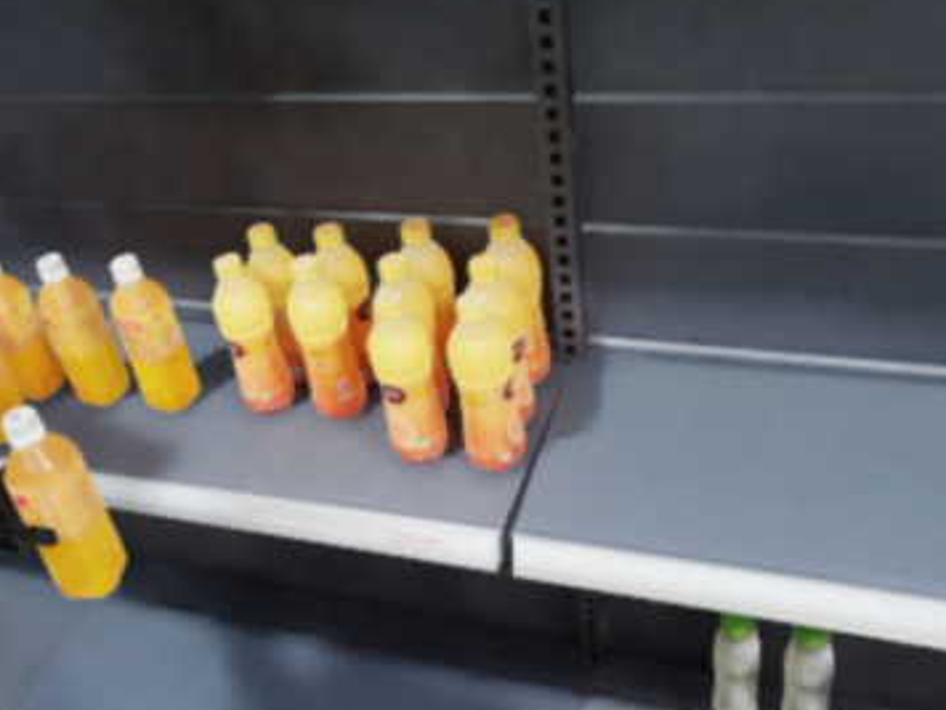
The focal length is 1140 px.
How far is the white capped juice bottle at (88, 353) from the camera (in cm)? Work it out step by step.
Actual span ≈ 18.0 cm
Endpoints: (56, 279), (111, 403)
Span in the image = √((111 − 56)² + (403 − 279)²) = 136 px
Depth = focal length × actual span / span in the image = 1140 × 18.0 / 136 = 150.9 cm
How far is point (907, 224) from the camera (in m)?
1.09
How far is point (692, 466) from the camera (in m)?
1.17
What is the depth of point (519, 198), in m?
1.24
